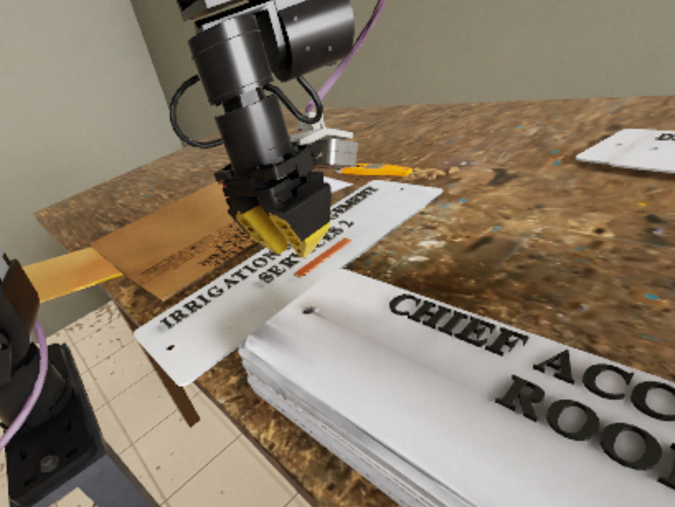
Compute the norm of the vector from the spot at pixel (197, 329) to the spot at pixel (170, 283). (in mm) Roughly 120 millimetres in a straight line.
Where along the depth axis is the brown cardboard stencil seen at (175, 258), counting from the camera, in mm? Roughly 537 millimetres.
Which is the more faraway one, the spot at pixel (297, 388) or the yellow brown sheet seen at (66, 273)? The yellow brown sheet seen at (66, 273) is further away.
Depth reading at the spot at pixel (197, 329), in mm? Roughly 394 millimetres from the viewpoint.
